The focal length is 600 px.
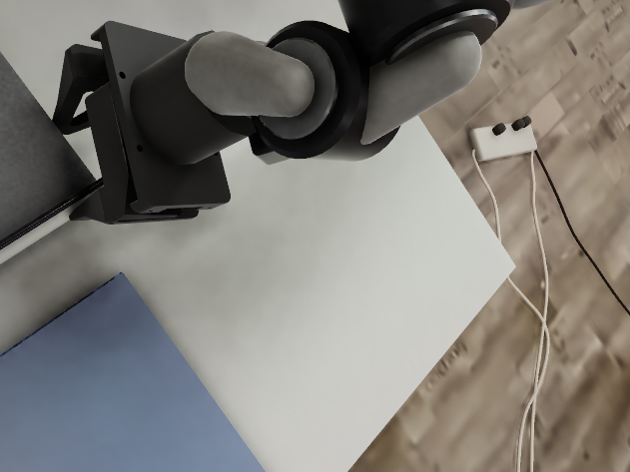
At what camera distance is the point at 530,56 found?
1.967 meters

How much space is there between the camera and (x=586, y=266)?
190.7 cm

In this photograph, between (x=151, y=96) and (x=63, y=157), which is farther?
(x=63, y=157)

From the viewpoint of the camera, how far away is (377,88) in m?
0.245

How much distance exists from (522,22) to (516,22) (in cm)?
3.0

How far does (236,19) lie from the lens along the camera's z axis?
0.508 metres

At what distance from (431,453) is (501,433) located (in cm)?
24.0

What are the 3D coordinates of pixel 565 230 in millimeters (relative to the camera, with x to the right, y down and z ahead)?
(764, -19, 1889)

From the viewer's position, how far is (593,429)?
1780mm

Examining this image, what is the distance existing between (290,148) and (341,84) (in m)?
0.035

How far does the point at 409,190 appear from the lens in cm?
57.4

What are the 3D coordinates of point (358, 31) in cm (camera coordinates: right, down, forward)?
(1.7, -8.0, 23.7)

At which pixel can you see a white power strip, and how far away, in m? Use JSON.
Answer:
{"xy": [507, 142], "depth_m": 1.784}

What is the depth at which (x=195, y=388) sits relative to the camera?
420 mm

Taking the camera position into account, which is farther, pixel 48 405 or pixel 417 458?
pixel 417 458

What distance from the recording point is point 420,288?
0.558 metres

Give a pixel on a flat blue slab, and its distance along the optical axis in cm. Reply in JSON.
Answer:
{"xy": [84, 390], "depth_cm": 38.2}

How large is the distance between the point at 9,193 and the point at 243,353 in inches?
8.03

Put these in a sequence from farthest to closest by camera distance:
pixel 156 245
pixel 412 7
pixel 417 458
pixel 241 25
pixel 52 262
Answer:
pixel 417 458 → pixel 241 25 → pixel 156 245 → pixel 52 262 → pixel 412 7
